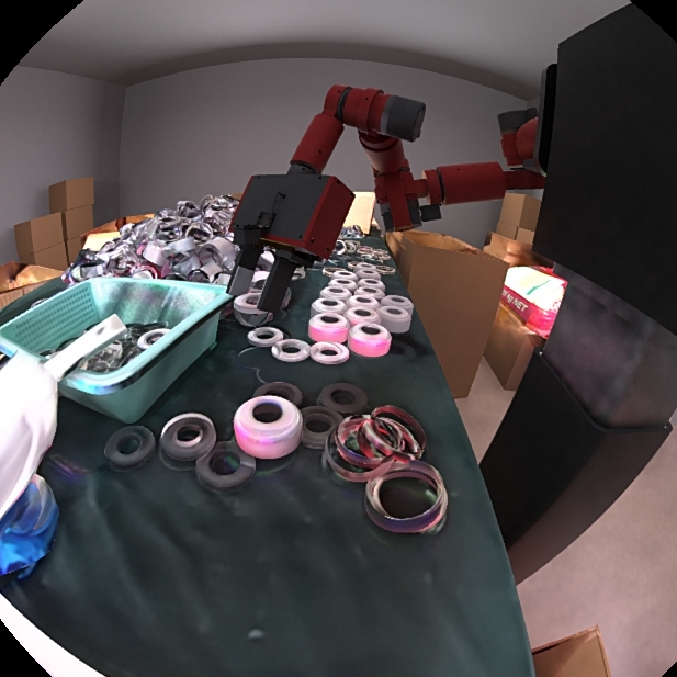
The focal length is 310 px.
Measured from the camera, pixel (x=528, y=166) is 402 mm away.
Seen from the camera, the sleeve near (x=262, y=440) lies at a depth of 259 mm.
The direct distance between pixel (x=437, y=314) and the washer near (x=249, y=471) works out to 1119 mm.
Along the camera's viewing axis, pixel (x=437, y=314) is 1232 mm out.
Seen from the camera, the white plastic scoop near (x=31, y=388) lies at a depth of 203 mm.
Pixel (x=330, y=361) appears at a camera distance of 433 mm.
